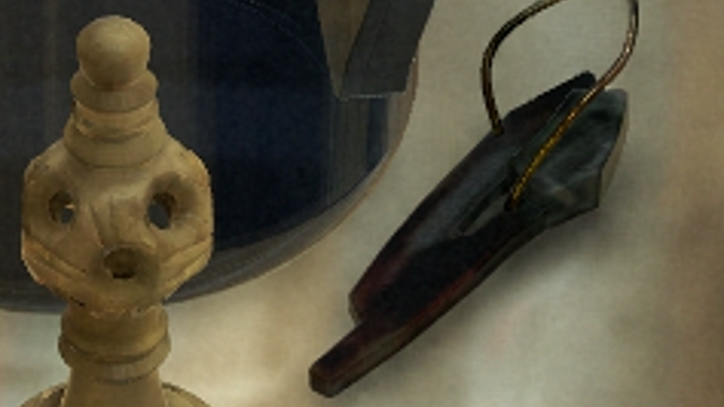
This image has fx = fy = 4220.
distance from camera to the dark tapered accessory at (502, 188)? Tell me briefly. Its depth is about 0.557 m.
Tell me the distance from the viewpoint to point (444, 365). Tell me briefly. I'd say 0.535 m.
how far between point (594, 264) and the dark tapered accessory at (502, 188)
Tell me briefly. About 0.016 m.
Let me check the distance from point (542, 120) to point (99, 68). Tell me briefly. The distance is about 0.140 m.
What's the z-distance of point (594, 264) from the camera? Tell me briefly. Around 0.552 m.
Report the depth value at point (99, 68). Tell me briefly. Approximately 0.436 m.
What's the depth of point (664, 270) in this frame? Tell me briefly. Approximately 0.552 m.
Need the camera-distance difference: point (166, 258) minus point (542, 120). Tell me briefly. Depth difference is -0.122 m.
